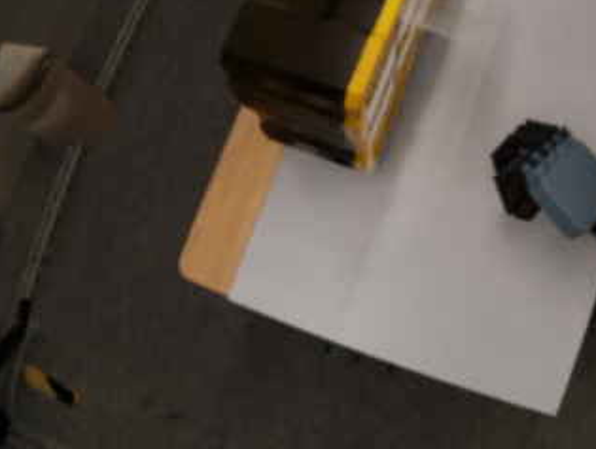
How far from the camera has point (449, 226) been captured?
0.809m

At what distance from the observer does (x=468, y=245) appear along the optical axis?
2.630 feet

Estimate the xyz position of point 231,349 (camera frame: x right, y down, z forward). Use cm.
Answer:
(-16.9, 31.4, 146.0)

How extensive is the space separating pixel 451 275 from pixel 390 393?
676mm

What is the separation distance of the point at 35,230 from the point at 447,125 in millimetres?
1252

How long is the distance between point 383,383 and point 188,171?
0.734 meters

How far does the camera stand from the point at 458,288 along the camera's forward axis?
0.796 metres

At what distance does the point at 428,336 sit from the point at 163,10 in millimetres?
1266

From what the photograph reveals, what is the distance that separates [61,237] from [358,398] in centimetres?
91.0

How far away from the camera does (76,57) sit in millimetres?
1642

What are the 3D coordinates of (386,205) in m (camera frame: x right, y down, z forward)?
(0.126, -0.027, 0.827)

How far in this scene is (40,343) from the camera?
1.548 m

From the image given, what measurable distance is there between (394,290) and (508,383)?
209mm

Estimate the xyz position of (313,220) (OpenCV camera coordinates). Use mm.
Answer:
(22, -5, 841)

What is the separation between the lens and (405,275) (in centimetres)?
81.1

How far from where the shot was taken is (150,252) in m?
1.526

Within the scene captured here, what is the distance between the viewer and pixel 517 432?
1322 millimetres

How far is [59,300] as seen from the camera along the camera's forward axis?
1.553 m
